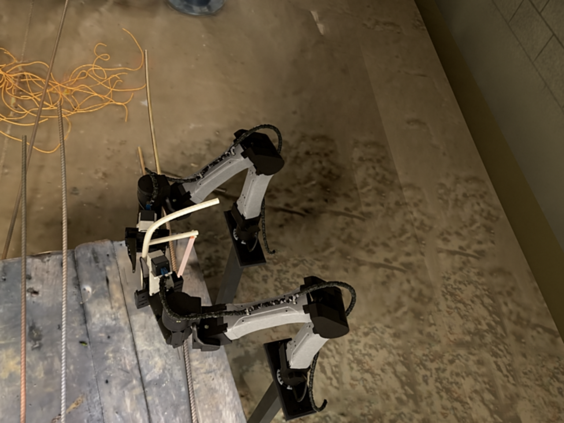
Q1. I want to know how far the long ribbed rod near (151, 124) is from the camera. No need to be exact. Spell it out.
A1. One hundred eighty-four centimetres.

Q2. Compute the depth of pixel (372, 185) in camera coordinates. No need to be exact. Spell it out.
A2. Two hundred sixty-five centimetres.

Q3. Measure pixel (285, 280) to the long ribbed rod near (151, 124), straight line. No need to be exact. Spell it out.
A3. Eighty-four centimetres.

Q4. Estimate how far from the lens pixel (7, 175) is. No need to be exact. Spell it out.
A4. Two hundred fifteen centimetres.

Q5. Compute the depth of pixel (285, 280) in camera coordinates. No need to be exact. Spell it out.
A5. Two hundred eighteen centimetres.

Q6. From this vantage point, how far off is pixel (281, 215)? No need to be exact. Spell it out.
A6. Two hundred thirty-eight centimetres.

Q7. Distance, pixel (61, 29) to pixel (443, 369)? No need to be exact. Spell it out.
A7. Two hundred twenty-four centimetres.

